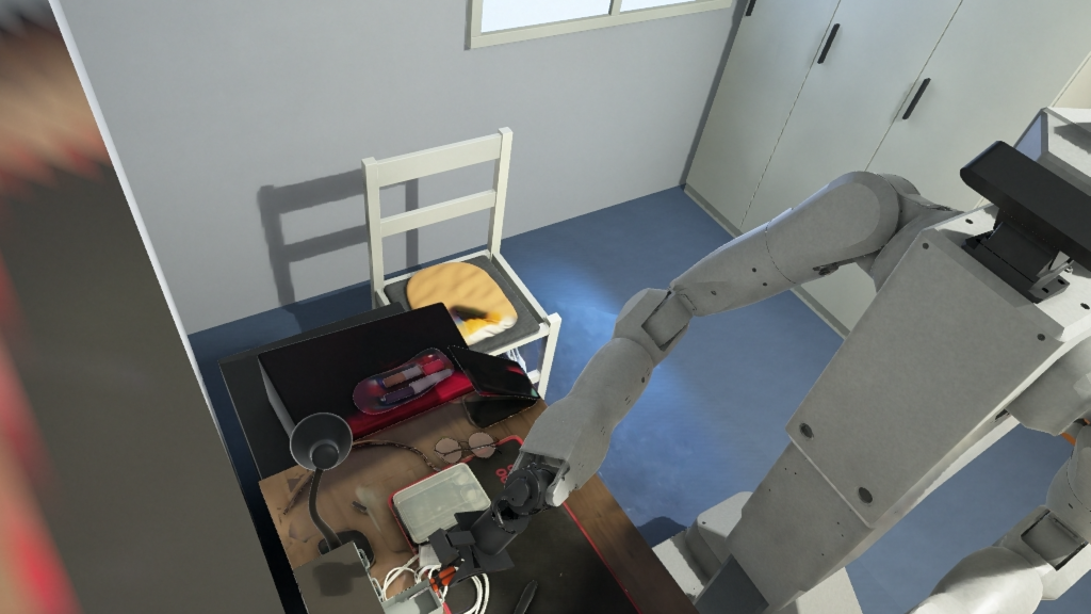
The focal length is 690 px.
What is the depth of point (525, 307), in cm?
222.8
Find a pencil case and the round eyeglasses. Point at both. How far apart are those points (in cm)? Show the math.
Pencil case: at (370, 401), depth ≈ 148.1 cm
Round eyeglasses: at (482, 449), depth ≈ 143.5 cm
Gap in the image plane ≈ 26.2 cm
Depth gap = 148.1 - 143.5 = 4.6 cm
Distance = √(gap in the image plane² + depth gap²) = √(26.2² + 4.6²) = 26.6 cm
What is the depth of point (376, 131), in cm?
232.8
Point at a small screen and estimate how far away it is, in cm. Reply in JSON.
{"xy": [514, 384], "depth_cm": 152.2}
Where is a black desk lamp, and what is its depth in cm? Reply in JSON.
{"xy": [323, 436], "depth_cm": 105.6}
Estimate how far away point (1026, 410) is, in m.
0.812
